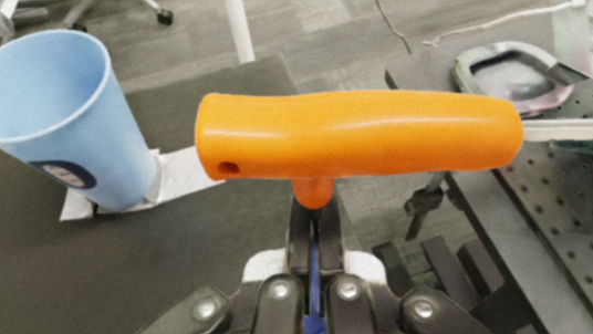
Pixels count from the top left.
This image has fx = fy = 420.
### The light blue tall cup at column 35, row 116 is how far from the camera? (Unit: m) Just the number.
0.314

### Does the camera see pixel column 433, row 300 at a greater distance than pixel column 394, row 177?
Nope.

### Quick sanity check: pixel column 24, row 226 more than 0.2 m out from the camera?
Yep.

